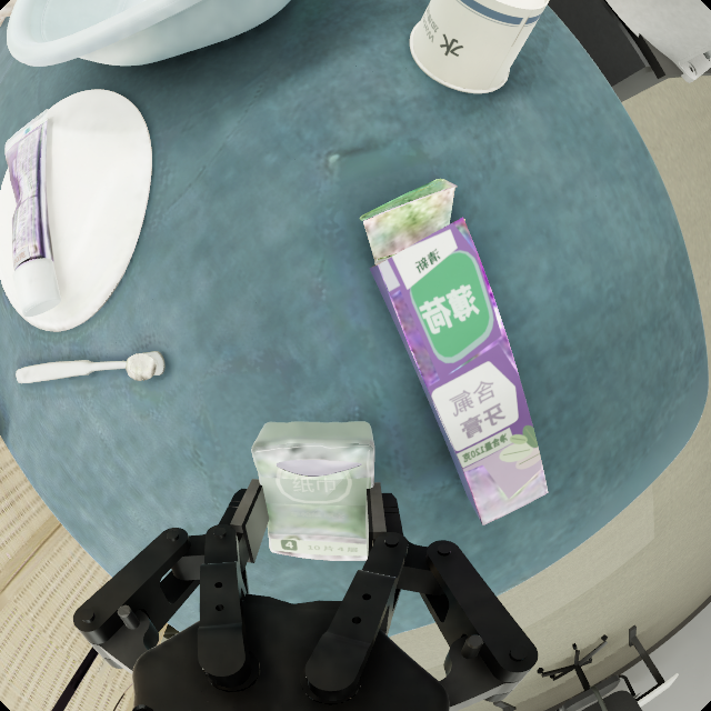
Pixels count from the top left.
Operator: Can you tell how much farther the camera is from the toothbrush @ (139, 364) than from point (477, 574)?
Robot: 10.8cm
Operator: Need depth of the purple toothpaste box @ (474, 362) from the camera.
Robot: 17.7cm
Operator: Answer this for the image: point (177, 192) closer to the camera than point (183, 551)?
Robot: no
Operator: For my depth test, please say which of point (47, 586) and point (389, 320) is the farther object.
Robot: point (47, 586)
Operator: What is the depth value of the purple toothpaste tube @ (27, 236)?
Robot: 14.6cm
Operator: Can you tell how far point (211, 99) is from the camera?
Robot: 17.2cm
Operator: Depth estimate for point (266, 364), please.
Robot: 21.6cm
